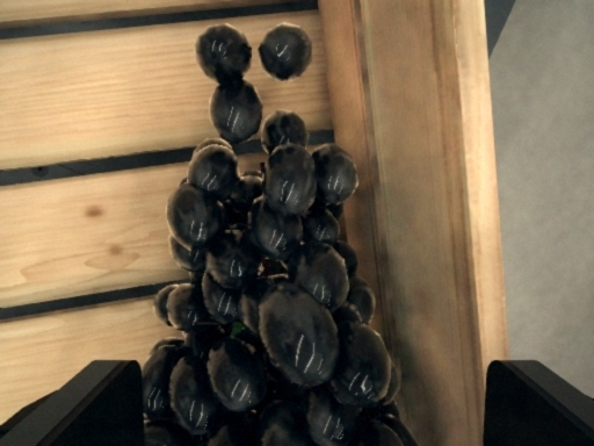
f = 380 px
The end effector points straight at the spot at x=500, y=343 after shifting 5 cm to the right and 0 cm up.
The end effector points straight at the spot at x=30, y=144 after shifting 14 cm to the left and 6 cm up.
The end effector points straight at the spot at x=426, y=266 after shifting 4 cm to the right and 2 cm up.
The forward offset of the spot at x=426, y=266 from the gripper's fingertips along the gripper's axis is 5 cm.
In the gripper's forward direction, the gap from the tips to the spot at x=30, y=144 measures 14 cm.
